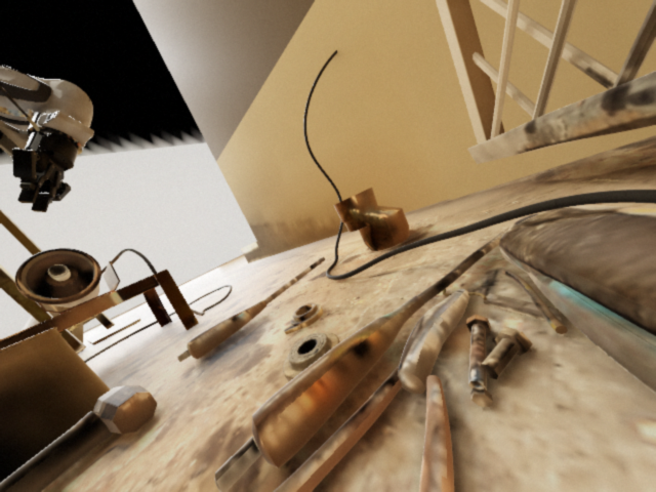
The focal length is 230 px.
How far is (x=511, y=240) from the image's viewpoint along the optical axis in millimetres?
191

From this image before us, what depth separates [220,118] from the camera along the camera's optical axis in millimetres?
1237

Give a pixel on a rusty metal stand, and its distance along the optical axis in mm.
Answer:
(170, 290), 559 mm

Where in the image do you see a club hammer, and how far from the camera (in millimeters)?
(36, 476), 192 millimeters

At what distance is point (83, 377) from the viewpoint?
0.29 meters

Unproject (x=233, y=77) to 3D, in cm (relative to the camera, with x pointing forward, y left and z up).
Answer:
(104.3, 43.7, 77.7)

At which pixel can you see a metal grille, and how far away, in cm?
(598, 115), 21.1 cm

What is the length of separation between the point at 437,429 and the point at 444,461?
1.2 centimetres

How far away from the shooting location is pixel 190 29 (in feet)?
3.60

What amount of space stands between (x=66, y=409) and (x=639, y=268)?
51.3cm

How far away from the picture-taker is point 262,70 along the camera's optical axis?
0.92 metres

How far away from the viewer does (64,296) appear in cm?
37.7

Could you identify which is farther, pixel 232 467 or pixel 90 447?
pixel 90 447

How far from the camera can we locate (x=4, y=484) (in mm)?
185

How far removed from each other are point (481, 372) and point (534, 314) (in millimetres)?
63

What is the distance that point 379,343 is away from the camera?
16.5 centimetres

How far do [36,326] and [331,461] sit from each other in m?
0.62

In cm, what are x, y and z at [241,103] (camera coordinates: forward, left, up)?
(107.8, 41.3, 68.1)

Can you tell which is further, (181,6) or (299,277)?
(181,6)

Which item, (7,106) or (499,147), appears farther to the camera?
(7,106)
